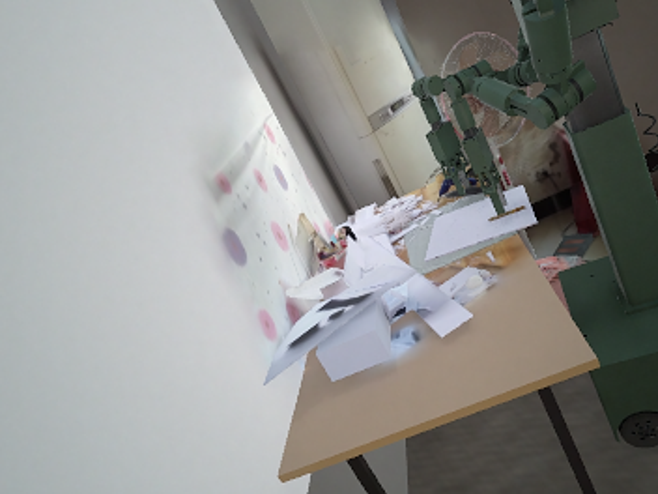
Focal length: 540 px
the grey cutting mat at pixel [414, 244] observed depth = 5 ft
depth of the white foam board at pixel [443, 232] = 5 ft
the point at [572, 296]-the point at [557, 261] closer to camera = the point at [572, 296]
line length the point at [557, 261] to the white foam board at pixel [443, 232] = 2 ft
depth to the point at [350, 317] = 4 ft
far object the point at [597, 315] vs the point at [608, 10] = the point at [597, 315]
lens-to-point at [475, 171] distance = 5 ft
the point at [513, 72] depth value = 5 ft
